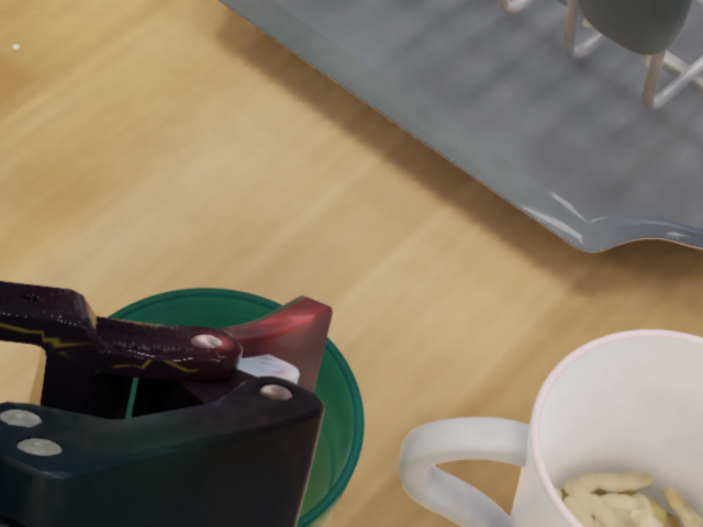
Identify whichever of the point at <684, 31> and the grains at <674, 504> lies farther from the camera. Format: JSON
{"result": "point at <684, 31>"}
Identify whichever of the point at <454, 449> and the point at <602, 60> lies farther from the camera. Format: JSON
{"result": "point at <602, 60>"}
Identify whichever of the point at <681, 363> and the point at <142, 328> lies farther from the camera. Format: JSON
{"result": "point at <681, 363>"}
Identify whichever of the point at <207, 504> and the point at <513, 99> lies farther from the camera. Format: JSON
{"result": "point at <513, 99>"}
